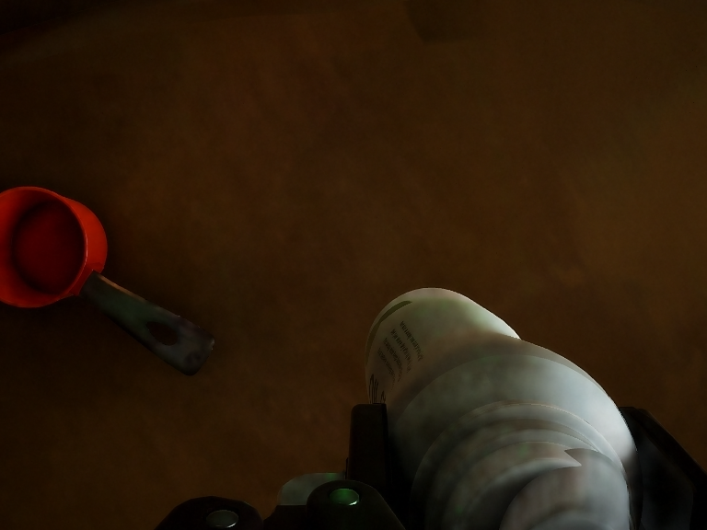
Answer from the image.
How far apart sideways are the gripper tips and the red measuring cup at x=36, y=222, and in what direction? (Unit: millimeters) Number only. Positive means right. -189
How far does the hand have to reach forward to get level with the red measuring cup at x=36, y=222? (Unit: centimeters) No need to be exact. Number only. 22
